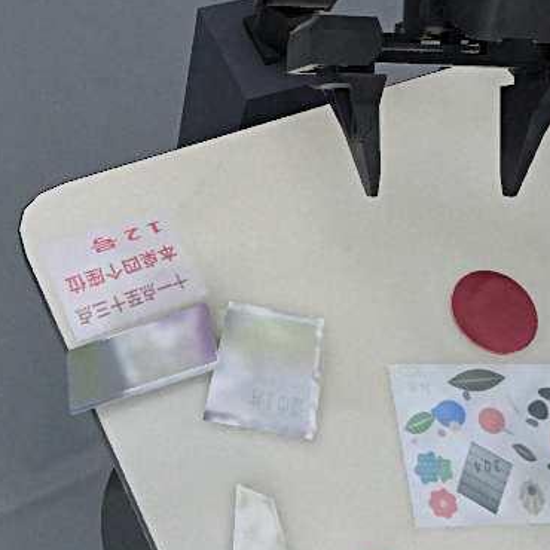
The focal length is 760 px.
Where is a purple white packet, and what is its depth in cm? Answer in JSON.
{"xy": [101, 384], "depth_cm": 64.0}
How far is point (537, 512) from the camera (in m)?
0.66
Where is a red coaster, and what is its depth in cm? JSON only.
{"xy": [489, 321], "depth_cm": 73.8}
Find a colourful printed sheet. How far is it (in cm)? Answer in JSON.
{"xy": [480, 476], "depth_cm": 66.6}
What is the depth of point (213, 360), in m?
0.66
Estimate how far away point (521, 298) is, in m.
0.76
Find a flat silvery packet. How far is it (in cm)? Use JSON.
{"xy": [265, 384], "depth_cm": 66.9}
